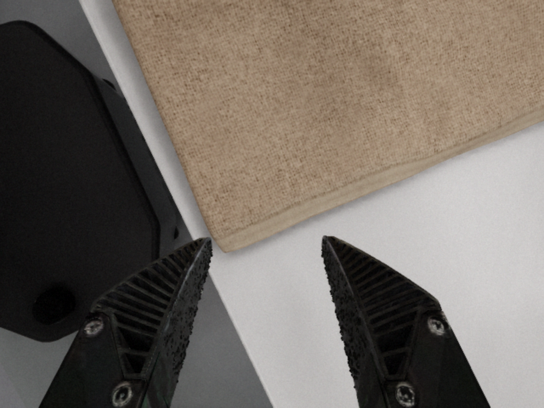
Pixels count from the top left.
- the spot at pixel (499, 303) left/right of gripper: right
- the spot at pixel (98, 3) lateral side vs the fingertips: left
- left or right from the gripper to the spot at pixel (305, 359): right
- depth reading for the spot at pixel (499, 303): 0.257m
